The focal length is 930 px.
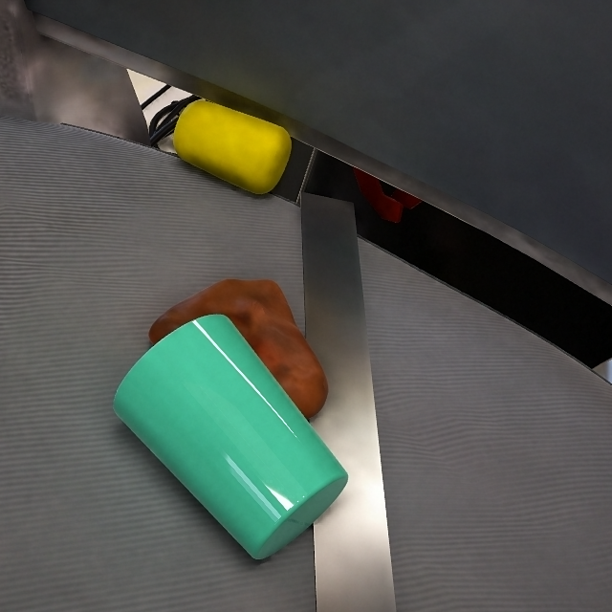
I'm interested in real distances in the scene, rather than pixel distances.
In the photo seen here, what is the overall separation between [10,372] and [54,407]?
21 millimetres

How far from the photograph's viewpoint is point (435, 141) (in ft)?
1.289

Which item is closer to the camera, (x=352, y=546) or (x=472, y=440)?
(x=352, y=546)

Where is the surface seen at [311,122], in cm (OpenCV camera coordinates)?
(0.2, -8.3, 42.1)

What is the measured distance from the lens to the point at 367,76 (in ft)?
1.254

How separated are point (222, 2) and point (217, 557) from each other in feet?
0.724

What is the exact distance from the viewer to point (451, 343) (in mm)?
394

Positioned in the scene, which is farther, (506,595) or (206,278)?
(206,278)

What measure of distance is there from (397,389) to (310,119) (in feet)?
0.436

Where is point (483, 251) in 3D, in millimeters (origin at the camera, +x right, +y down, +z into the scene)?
(112, -35, 590)

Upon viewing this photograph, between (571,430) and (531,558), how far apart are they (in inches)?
2.80

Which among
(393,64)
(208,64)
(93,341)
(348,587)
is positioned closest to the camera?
(348,587)

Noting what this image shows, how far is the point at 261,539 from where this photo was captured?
0.272 meters

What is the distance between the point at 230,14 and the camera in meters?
0.384

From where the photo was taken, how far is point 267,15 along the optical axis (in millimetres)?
377

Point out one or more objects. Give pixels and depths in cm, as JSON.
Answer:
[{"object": "teal cup", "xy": [235, 430], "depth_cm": 27.6}, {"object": "yellow cylinder", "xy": [222, 137], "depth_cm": 41.9}]

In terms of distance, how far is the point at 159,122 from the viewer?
1.191 m

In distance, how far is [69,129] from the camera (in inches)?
17.41
